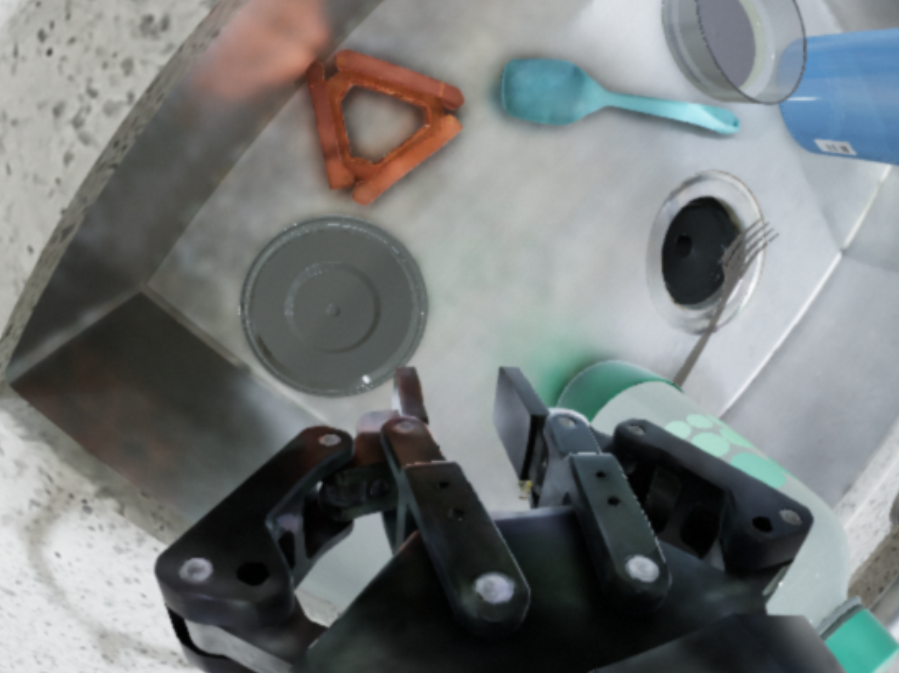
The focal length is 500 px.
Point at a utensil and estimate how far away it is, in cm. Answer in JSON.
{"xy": [690, 362], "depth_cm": 31.3}
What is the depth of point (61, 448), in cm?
14.7
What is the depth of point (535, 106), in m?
0.26
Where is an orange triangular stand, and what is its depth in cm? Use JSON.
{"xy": [328, 130], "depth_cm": 24.3}
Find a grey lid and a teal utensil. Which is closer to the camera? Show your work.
Grey lid: at (335, 306), depth ≈ 28.0 cm
Teal utensil: at (522, 81), depth ≈ 25.1 cm
Compare the depths: 25.1 < 28.0
Answer: teal utensil
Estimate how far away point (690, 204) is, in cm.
31.4
